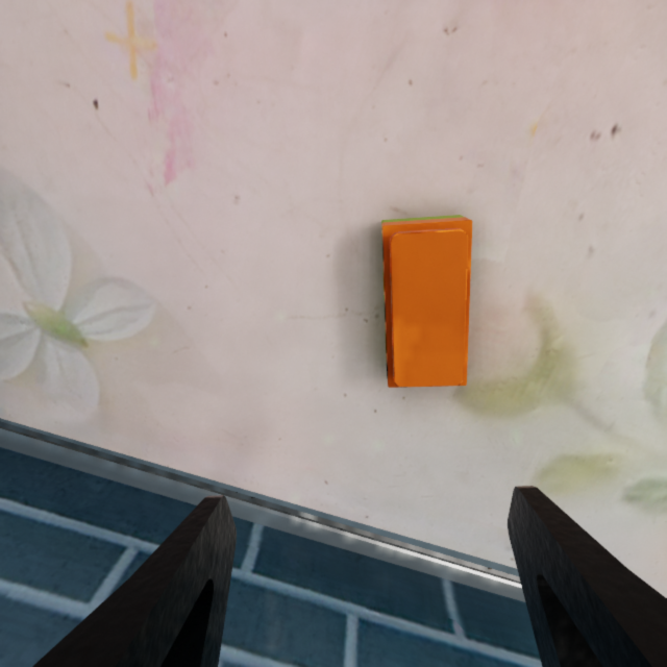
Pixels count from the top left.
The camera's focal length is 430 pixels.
closer: the point at 357,588 or the point at 330,380: The point at 330,380
the point at 664,7 to the point at 357,588 dist: 0.291 m
nearer of the point at 664,7 and the point at 298,588: The point at 664,7
